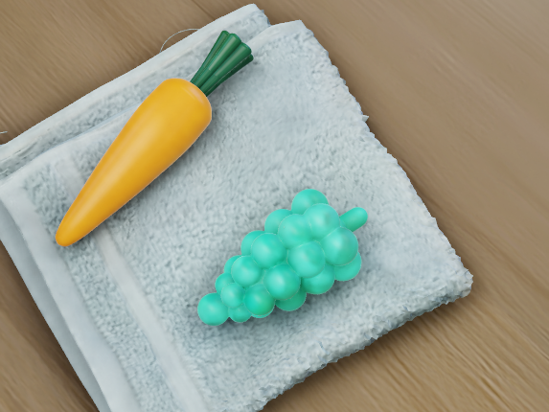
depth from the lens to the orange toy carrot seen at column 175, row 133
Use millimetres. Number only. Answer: 512
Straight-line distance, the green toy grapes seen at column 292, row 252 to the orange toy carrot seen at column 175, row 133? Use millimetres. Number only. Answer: 80
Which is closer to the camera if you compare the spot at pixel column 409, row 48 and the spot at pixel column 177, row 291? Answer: spot at pixel column 177, row 291
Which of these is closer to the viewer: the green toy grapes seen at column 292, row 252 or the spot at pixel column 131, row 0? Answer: green toy grapes seen at column 292, row 252
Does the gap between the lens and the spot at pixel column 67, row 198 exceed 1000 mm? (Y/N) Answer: N.
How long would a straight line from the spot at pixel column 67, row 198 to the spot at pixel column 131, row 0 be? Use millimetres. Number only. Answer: 124
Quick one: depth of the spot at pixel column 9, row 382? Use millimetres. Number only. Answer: 510
